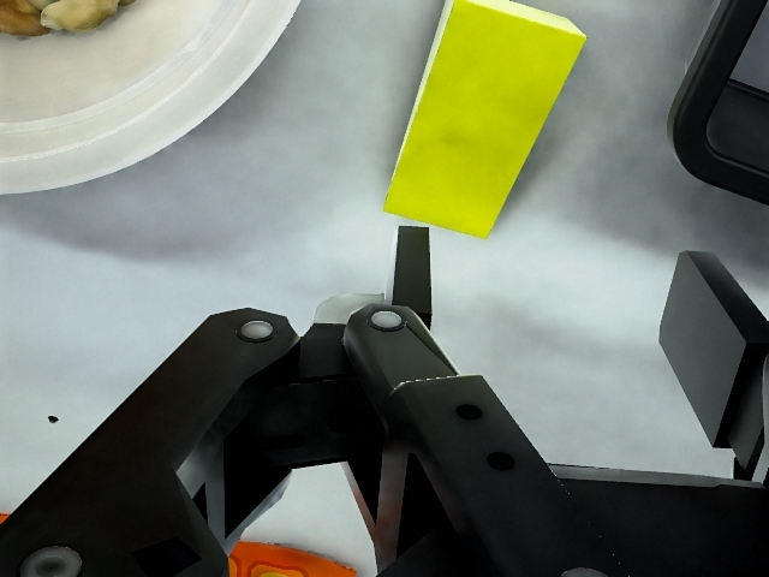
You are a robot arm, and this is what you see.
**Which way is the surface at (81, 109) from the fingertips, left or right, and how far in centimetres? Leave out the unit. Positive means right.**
-9.5

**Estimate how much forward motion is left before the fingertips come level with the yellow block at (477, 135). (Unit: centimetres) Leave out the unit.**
4.3

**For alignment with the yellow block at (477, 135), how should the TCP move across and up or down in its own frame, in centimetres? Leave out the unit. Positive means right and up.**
(-1.1, 1.7)

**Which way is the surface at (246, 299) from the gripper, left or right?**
left

